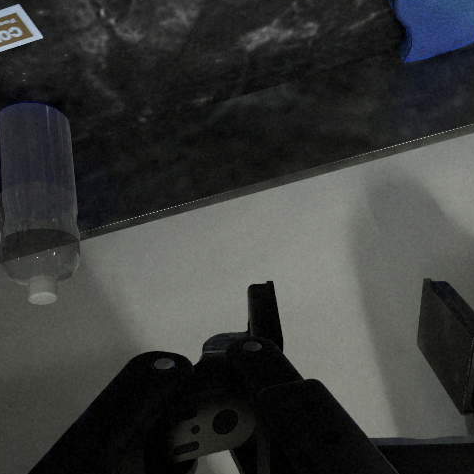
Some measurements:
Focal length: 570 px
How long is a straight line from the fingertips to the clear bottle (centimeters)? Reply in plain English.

I'd put it at 35.7 centimeters.

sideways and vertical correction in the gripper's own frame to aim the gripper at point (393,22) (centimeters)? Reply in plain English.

The gripper should go 10.9 centimeters to the right and 9.9 centimeters up.

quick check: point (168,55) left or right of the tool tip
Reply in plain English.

Should be left.

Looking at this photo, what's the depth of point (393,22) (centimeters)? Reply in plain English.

Looks like 50.7 centimeters.

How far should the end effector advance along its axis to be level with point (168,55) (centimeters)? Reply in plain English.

36.9 centimeters from the fingertips.

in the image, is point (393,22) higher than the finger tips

Yes.

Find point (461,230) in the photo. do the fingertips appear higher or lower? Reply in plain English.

The fingertips are lower in the photo.

